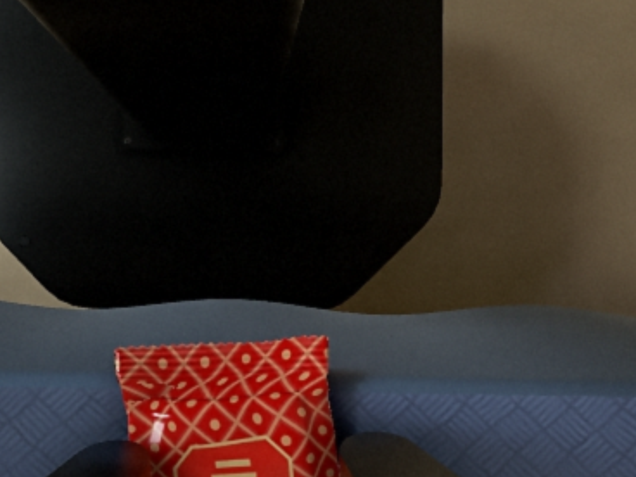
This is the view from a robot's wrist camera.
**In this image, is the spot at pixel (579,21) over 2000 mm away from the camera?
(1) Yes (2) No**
2

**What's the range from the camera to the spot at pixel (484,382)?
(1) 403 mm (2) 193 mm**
2

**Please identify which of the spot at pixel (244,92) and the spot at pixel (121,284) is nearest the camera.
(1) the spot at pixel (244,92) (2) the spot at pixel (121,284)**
1

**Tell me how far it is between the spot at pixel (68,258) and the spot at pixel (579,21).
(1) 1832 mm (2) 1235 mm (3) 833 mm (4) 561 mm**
3

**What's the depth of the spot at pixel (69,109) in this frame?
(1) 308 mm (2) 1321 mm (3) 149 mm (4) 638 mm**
4

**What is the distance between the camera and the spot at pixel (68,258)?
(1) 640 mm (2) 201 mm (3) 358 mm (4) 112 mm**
1

